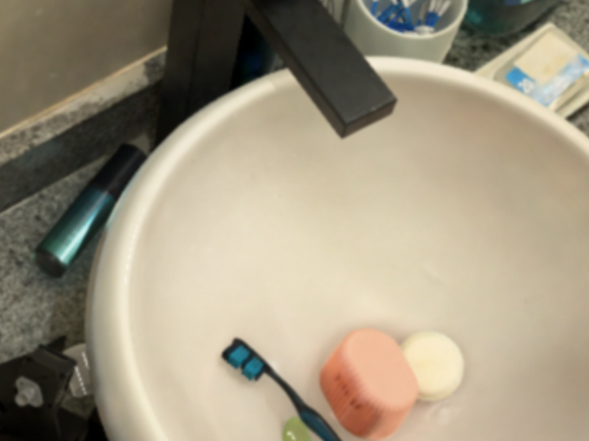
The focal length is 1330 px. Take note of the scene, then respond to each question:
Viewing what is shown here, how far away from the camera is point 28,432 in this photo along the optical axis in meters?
0.789

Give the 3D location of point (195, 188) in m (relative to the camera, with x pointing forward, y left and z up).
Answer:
(0.855, 0.064, 0.020)

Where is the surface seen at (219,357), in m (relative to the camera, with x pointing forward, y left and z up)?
(0.866, 0.049, -0.090)

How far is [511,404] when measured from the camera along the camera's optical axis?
891 millimetres

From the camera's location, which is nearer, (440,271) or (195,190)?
(195,190)

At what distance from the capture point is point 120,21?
87.7 centimetres

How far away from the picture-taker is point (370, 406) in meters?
0.848

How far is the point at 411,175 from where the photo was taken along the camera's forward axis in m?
0.931

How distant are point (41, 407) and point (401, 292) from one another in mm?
276

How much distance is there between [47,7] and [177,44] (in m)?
0.088

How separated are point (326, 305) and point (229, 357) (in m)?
0.088

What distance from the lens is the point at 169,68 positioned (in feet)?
2.876

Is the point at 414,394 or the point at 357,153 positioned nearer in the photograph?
the point at 414,394

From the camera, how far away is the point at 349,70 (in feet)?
2.339

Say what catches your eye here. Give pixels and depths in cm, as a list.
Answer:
- pink holder lid [374, 407]: 84.6 cm

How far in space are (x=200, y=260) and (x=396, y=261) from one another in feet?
0.468

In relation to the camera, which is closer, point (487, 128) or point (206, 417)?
point (206, 417)

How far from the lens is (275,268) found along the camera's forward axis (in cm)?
90.5
